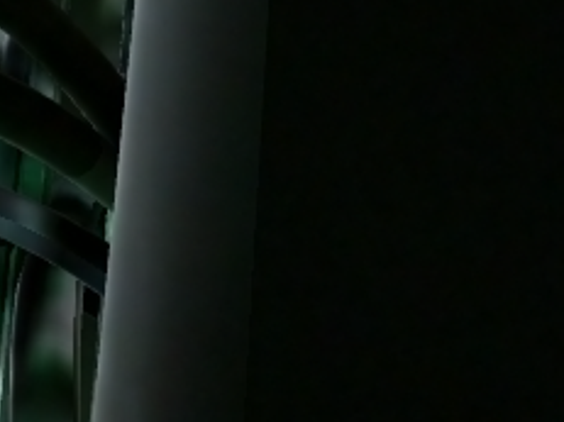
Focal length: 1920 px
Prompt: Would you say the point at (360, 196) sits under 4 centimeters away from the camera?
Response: No.

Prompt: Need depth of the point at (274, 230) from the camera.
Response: 8.2 centimeters from the camera.

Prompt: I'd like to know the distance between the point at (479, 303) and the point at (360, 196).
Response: Roughly 0.7 centimeters in a straight line.

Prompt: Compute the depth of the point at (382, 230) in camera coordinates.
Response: The camera is 8.2 centimeters from the point at (382, 230).

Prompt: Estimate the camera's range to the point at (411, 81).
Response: The camera is 8.6 centimeters from the point at (411, 81).

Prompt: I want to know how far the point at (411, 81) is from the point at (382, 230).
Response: roughly 0.8 centimeters

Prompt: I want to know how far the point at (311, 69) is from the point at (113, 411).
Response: It comes to 1.8 centimeters.

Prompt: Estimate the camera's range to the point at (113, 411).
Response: It's about 8.3 centimeters away.

